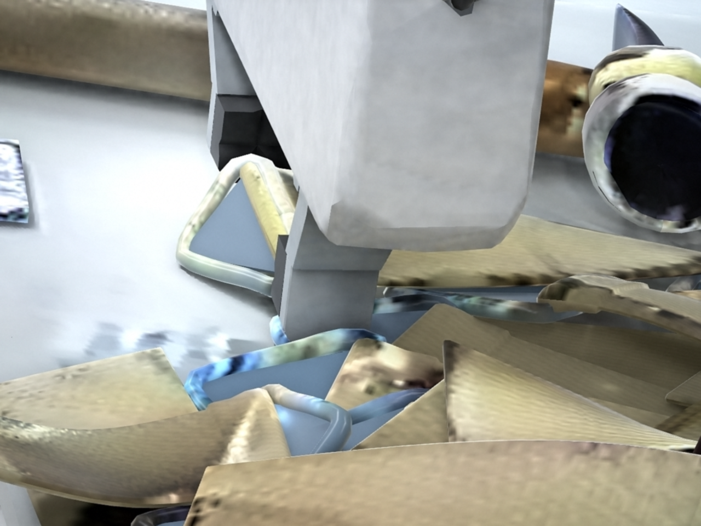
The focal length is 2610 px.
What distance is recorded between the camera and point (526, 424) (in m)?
0.433

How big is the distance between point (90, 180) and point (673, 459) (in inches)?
9.05

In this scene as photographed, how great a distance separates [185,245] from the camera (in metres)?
0.563

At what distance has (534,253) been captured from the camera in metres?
0.574

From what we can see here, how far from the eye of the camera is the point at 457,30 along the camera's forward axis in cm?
43.8

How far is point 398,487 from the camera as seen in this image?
41.2cm

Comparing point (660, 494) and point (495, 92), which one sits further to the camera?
point (495, 92)

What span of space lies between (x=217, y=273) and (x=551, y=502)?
15.9cm

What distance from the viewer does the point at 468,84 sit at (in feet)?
1.450

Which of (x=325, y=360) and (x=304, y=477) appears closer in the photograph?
(x=304, y=477)

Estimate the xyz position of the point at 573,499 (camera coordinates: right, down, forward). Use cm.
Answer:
(3.5, 3.7, 40.9)

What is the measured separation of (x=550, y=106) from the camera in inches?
25.36

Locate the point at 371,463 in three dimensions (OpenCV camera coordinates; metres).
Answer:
(0.003, 0.032, 0.414)

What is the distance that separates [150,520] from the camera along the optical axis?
1.396 feet

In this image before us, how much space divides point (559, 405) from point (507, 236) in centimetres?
14.3

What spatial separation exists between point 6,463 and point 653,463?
103mm

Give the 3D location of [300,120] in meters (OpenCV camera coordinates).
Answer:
(-0.009, -0.026, 0.469)

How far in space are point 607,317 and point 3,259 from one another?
0.432 feet

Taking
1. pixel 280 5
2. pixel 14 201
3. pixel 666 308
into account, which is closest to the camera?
pixel 280 5

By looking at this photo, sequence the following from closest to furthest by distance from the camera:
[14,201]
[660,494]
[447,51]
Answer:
1. [660,494]
2. [447,51]
3. [14,201]

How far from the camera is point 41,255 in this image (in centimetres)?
55.9

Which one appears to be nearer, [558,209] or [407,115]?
[407,115]

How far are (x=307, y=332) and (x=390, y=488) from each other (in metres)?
0.113
